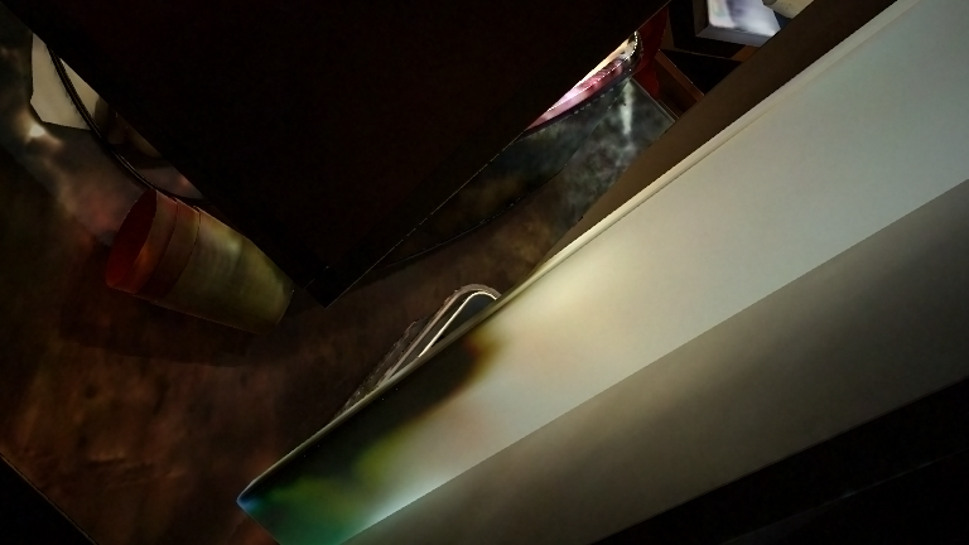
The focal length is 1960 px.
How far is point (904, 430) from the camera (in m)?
0.489
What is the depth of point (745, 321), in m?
0.702
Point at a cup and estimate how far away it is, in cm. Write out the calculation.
Pixel: (144, 222)
Edges: (118, 288), (164, 195)
Size in pixels = √((164 - 118)² + (288 - 195)²) = 104 px
Physical size ≈ 7.4 cm
Distance = focal length × physical size / size in pixels = 1960 × 7.4 / 104 = 139.5 cm
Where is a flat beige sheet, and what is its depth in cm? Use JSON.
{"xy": [44, 92], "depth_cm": 145.6}
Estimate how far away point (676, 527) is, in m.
0.589
